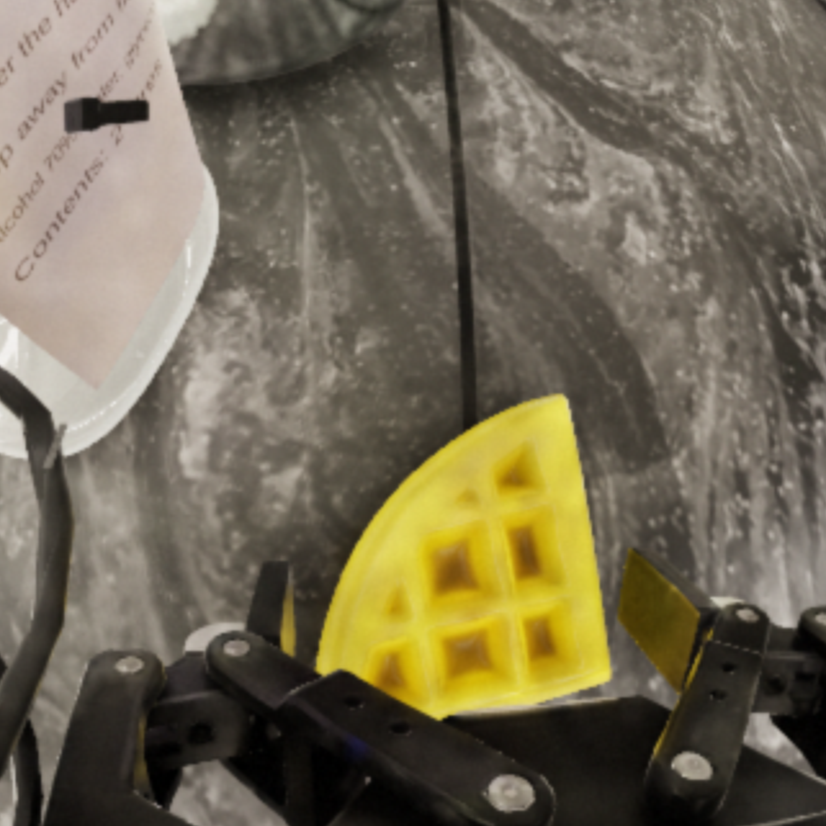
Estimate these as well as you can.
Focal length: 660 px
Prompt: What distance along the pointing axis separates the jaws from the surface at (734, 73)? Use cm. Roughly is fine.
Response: 11 cm.

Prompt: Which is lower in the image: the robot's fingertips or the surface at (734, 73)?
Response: The robot's fingertips.

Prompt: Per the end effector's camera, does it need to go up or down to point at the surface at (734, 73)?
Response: Up.

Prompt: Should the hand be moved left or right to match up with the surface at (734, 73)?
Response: Right.

